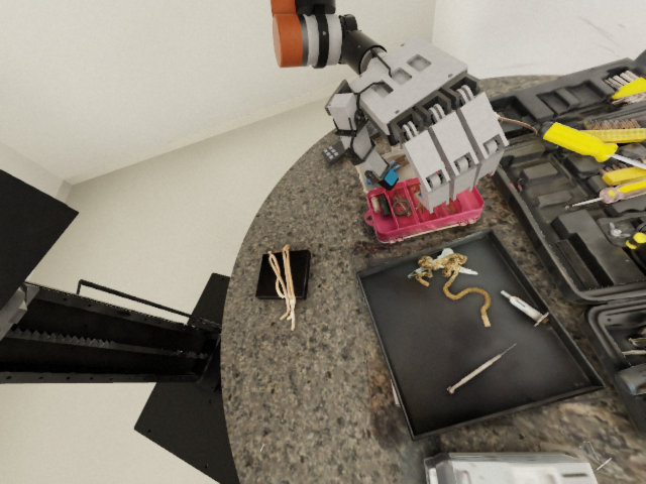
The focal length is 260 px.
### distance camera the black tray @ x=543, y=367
32.1 centimeters

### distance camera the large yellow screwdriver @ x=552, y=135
41.1 centimeters

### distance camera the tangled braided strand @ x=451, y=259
40.0 centimeters

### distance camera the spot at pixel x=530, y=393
31.3 centimeters

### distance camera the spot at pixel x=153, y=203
185.4 centimeters

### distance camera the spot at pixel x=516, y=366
32.8 centimeters

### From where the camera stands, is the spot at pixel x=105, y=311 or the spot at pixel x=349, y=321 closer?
The spot at pixel x=349, y=321

